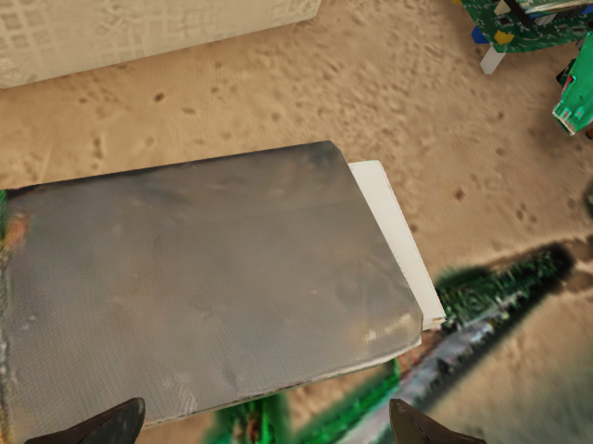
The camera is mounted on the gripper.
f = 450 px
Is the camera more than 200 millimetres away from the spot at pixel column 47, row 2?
Yes.

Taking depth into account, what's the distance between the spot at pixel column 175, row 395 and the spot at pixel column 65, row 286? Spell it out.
Eighty-seven millimetres.

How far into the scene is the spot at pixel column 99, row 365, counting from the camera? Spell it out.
Two hundred thirty-seven millimetres.

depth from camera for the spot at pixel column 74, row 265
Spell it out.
Two hundred fifty-eight millimetres.

